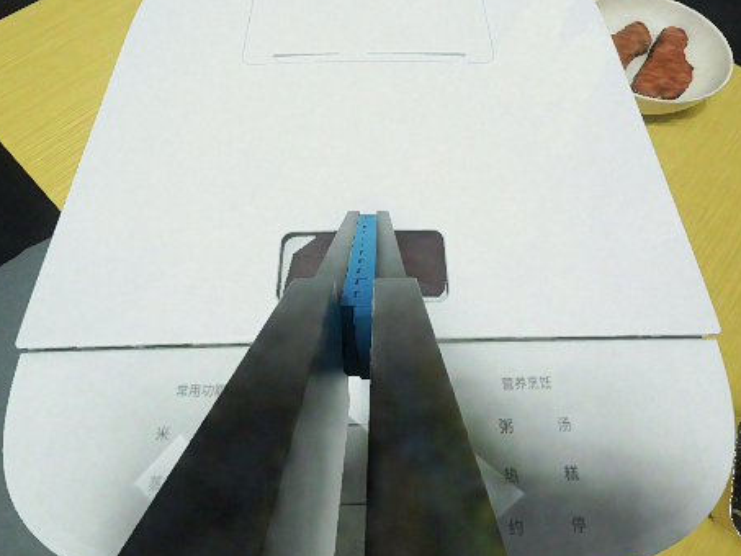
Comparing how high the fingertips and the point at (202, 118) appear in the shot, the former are lower.
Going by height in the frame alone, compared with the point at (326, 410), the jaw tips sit higher.
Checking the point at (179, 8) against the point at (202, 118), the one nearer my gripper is the point at (202, 118).
